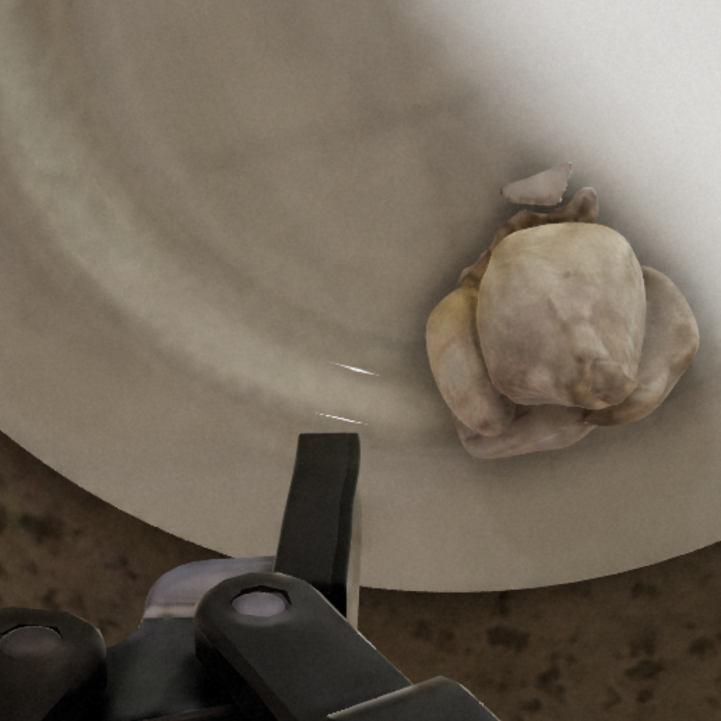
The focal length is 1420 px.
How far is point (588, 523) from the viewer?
265 millimetres

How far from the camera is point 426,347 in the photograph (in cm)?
25.4

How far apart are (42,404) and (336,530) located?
0.130 m

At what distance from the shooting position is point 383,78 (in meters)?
0.242

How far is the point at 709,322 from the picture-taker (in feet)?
0.837

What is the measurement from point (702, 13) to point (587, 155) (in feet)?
0.099

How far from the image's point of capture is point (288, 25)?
0.783 ft

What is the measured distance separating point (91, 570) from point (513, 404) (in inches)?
4.18

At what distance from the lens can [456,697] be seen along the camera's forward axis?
0.333ft

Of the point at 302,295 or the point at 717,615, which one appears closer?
the point at 302,295

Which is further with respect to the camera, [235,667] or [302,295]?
[302,295]

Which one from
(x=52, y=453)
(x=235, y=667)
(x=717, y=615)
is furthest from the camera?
(x=717, y=615)

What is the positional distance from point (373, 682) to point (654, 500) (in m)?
0.162

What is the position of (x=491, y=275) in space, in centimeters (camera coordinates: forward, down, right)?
(23.4, -1.4, 2.2)

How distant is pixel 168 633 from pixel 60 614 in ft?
0.038

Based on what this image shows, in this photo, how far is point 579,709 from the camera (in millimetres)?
309

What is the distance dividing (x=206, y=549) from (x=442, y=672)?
0.192ft

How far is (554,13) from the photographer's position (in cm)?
23.6

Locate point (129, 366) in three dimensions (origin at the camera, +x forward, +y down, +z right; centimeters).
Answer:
(25.5, 0.1, -4.1)

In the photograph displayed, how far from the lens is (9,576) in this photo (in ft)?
0.971

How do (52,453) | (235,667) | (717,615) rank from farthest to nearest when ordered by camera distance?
(717,615)
(52,453)
(235,667)

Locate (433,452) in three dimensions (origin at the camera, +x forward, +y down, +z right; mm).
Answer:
(262, 17, 14)
